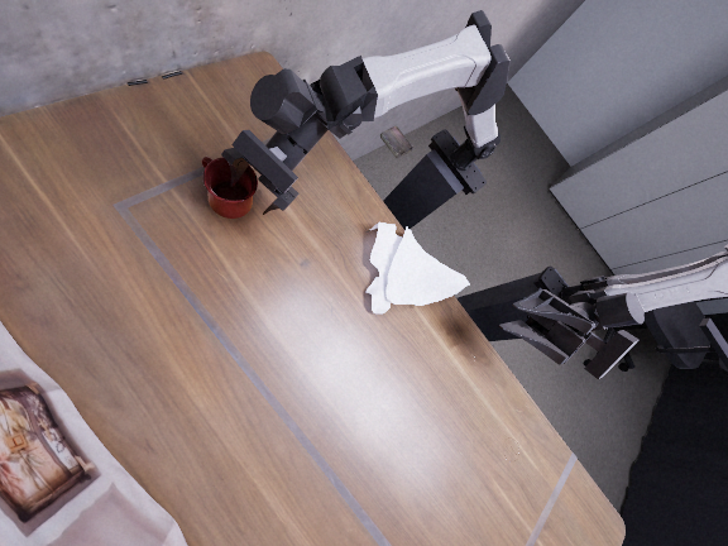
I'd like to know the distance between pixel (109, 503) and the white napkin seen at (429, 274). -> Looks like 663 millimetres.
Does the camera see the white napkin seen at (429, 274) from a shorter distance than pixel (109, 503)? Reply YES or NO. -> NO
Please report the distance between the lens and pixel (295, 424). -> Roughly 550 millimetres from the viewpoint.
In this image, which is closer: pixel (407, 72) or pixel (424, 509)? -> Pretty sure it's pixel (407, 72).
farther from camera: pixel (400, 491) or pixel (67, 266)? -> The farther one is pixel (400, 491).
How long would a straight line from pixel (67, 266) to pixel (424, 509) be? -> Around 767 millimetres, point to point.
